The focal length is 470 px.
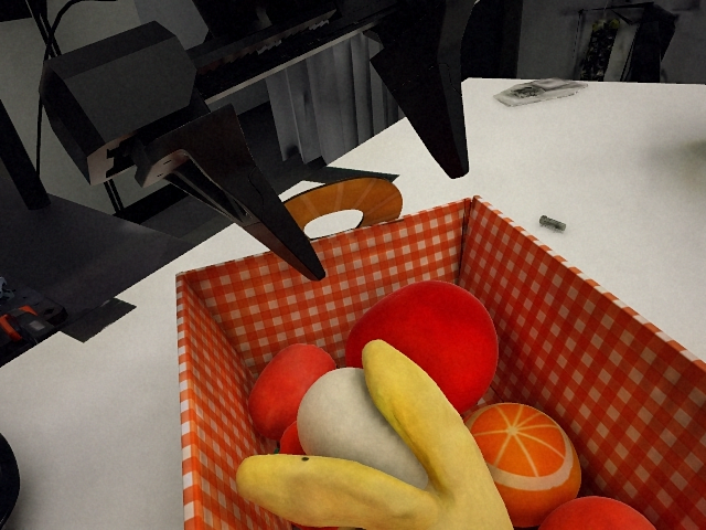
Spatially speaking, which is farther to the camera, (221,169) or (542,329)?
(542,329)

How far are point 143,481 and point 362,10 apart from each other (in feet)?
0.866

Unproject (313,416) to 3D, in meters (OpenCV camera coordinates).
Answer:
(-0.015, 0.056, 0.173)

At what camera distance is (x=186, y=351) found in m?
0.196

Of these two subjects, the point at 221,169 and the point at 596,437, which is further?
the point at 596,437

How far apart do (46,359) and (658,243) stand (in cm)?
50.6

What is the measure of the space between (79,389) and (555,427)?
0.996 ft

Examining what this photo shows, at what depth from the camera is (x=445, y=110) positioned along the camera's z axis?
0.209m

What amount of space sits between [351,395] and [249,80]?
0.404 ft

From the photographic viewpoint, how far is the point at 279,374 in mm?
237

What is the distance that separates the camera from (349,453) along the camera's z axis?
6.44 inches

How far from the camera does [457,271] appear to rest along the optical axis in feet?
0.977

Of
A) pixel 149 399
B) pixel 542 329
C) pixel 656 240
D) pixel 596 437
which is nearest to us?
pixel 596 437

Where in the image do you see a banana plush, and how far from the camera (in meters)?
[417,457], 0.162 meters

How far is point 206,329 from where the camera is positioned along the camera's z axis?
235 millimetres

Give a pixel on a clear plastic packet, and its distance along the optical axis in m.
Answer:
(552,85), 0.836 m

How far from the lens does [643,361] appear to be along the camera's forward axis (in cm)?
18.0

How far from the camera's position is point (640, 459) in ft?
0.600

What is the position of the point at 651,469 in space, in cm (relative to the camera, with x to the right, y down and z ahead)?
(11.4, 7.8, 17.9)
